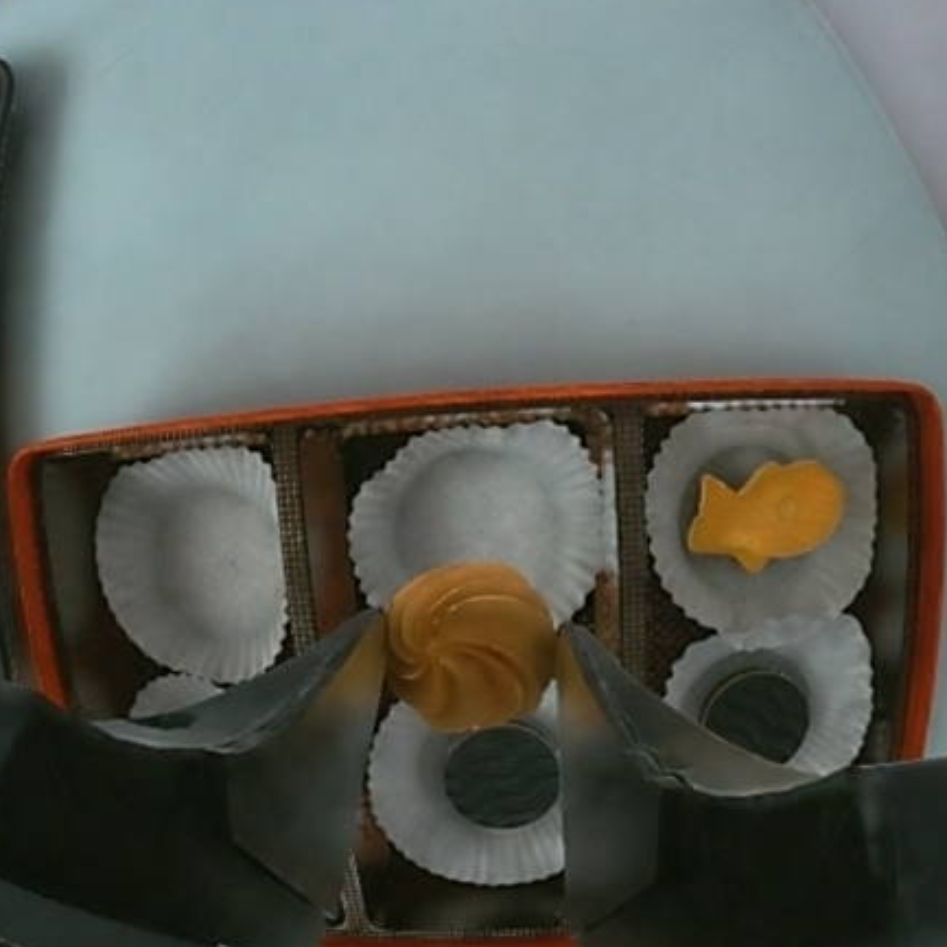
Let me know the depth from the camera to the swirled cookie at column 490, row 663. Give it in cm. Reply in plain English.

It's about 14cm away.

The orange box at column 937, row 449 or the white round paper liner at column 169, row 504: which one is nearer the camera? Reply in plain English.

The orange box, by the look of it.

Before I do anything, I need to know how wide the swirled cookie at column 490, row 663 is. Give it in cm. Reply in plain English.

My estimate is 4cm.

